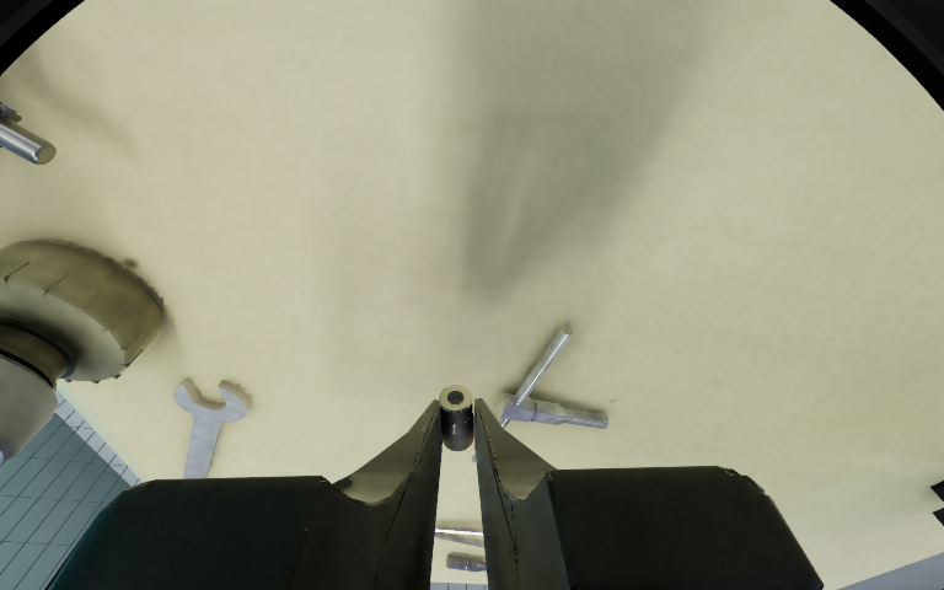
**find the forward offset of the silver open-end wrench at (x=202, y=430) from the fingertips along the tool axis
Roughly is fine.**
4 centimetres.

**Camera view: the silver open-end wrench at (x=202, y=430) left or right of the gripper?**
Left.

